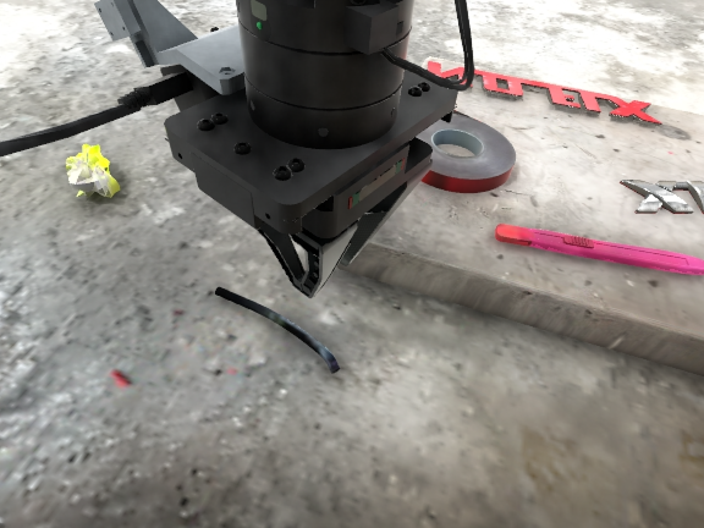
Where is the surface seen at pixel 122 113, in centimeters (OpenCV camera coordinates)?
(-9.7, -6.4, 19.8)

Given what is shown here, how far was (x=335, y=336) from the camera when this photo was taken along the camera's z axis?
0.985ft

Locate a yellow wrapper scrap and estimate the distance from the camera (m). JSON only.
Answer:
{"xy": [83, 177], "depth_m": 0.359}

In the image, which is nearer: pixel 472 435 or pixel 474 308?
pixel 472 435

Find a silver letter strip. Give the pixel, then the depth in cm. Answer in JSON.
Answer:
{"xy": [702, 196], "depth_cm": 34.8}

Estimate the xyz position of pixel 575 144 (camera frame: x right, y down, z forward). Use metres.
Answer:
(0.193, -0.103, 0.397)

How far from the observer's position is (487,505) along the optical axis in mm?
237

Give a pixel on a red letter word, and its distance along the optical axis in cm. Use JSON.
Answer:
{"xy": [620, 109], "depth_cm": 42.9}

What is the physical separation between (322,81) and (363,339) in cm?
19.1

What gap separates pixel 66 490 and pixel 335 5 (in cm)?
25.2

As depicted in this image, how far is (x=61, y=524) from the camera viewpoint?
22.2 cm

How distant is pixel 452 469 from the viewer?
24.8 centimetres

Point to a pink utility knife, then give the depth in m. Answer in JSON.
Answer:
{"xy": [548, 238], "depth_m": 0.309}

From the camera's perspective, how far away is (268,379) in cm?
27.8

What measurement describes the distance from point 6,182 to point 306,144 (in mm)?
351

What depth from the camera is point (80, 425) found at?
0.254m

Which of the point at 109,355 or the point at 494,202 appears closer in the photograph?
the point at 109,355

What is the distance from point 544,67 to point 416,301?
1.407 feet

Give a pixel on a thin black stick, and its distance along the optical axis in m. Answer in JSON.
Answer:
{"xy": [242, 302], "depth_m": 0.307}

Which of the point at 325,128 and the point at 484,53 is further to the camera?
the point at 484,53

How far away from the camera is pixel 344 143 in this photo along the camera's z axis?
159mm

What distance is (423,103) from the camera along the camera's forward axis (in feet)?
0.604
